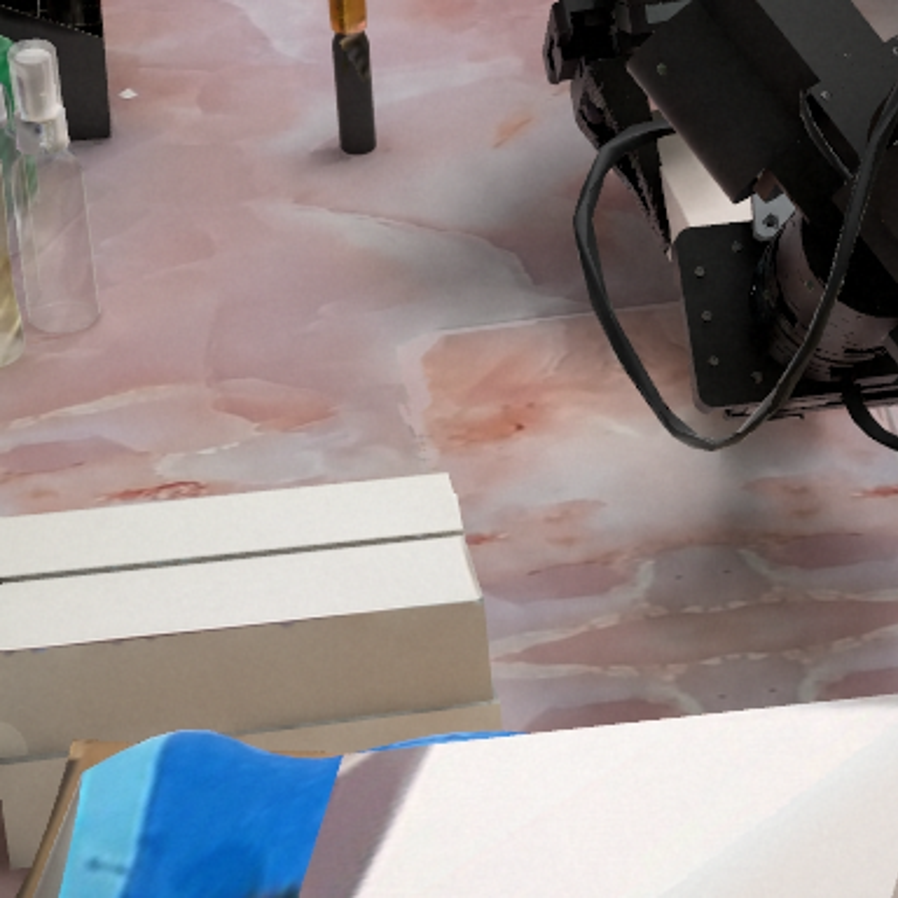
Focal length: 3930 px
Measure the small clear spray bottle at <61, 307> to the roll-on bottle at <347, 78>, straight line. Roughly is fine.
About 0.2 m.

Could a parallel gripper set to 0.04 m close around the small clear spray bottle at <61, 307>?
yes

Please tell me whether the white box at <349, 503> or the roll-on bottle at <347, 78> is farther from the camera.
the roll-on bottle

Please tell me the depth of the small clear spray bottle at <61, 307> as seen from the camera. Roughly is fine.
Looks like 1.6 m.

